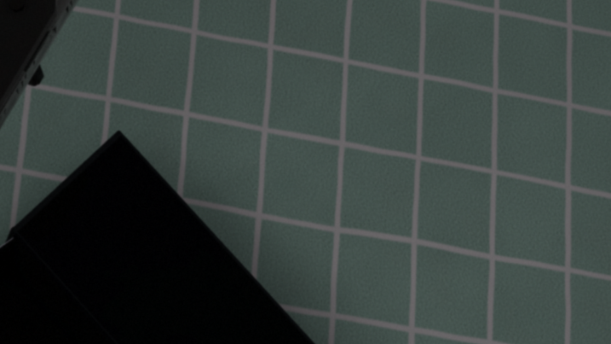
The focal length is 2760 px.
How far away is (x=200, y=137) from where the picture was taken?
4.408 feet

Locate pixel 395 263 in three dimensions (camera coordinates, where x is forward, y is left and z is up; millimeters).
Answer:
(1341, -44, -44)

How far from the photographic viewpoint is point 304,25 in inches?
54.73

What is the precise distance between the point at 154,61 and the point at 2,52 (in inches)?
14.56

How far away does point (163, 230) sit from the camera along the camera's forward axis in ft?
4.087

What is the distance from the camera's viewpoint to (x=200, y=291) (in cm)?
124.0

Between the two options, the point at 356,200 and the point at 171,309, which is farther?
the point at 356,200

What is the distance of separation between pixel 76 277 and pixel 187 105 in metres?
0.138

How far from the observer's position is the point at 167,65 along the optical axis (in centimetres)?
135.7

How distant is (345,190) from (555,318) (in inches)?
4.72

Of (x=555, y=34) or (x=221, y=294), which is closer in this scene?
(x=221, y=294)

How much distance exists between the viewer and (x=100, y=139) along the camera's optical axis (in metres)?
1.328

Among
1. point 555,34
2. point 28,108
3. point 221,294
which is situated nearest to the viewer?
point 221,294

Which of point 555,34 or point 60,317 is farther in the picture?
point 555,34

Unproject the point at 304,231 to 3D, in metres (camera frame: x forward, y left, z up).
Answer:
(1.335, 0.000, -0.029)

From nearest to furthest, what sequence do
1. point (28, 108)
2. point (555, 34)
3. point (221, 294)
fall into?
point (221, 294) → point (28, 108) → point (555, 34)

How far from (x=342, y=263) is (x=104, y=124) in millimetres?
133

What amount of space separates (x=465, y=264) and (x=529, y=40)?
13.9 cm

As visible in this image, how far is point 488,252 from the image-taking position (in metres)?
1.358

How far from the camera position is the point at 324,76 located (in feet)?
4.525

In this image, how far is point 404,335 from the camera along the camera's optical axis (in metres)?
1.323

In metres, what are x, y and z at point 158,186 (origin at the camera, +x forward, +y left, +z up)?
(1.249, 0.067, -0.007)

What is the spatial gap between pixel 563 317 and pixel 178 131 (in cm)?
20.9
